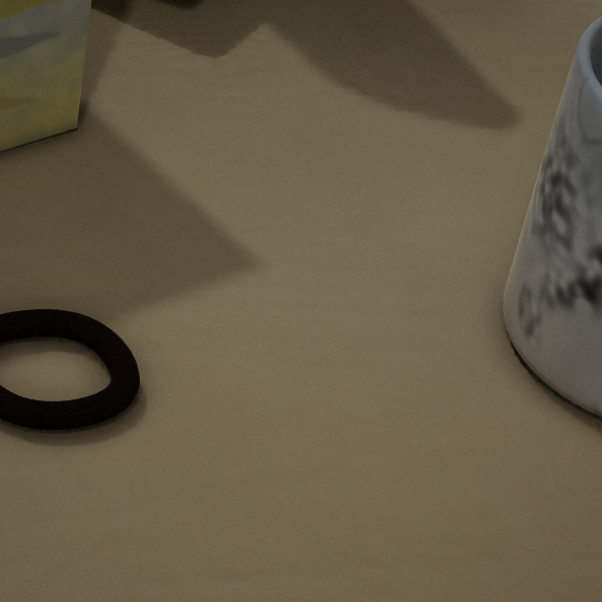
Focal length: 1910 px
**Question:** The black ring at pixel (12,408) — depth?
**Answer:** 54.5 cm

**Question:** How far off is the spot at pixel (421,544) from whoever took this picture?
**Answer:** 54.0 cm

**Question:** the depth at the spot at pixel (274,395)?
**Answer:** 57.8 cm

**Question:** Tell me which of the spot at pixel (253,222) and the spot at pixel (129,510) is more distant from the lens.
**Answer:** The spot at pixel (253,222)

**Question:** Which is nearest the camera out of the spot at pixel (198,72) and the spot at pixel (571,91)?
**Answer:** The spot at pixel (571,91)

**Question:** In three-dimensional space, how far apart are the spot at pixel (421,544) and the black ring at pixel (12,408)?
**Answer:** 12.2 cm

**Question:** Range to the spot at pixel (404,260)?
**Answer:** 64.1 cm

